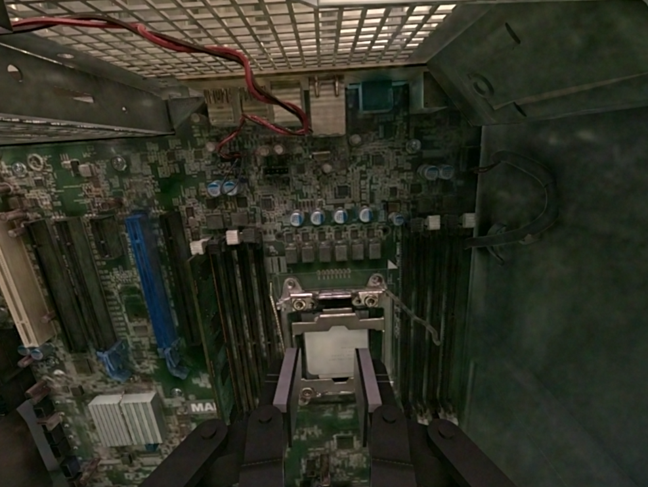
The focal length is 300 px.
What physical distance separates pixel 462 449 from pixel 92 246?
221 mm

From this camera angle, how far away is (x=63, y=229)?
7.01 inches

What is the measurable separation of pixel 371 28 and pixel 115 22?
0.154 metres

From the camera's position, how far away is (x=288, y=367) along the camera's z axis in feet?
0.445

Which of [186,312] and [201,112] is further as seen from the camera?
[186,312]

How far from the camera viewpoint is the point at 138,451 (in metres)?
0.242

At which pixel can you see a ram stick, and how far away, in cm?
[218, 376], 19.0 cm

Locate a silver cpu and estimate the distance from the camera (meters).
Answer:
[322, 361], 0.205 meters

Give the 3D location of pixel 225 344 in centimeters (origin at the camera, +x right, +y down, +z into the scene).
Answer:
(-6.6, 6.8, 20.5)

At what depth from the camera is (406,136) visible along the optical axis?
0.560ft

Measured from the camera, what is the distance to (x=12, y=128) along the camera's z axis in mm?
104

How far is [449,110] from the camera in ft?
0.547

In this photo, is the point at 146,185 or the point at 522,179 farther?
the point at 146,185

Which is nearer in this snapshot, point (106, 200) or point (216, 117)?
point (216, 117)

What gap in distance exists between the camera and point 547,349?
13.5cm

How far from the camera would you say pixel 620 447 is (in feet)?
0.337

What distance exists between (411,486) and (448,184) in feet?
0.488

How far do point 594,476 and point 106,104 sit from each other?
236 millimetres

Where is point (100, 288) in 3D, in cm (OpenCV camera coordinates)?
(-14.5, 2.9, 19.8)
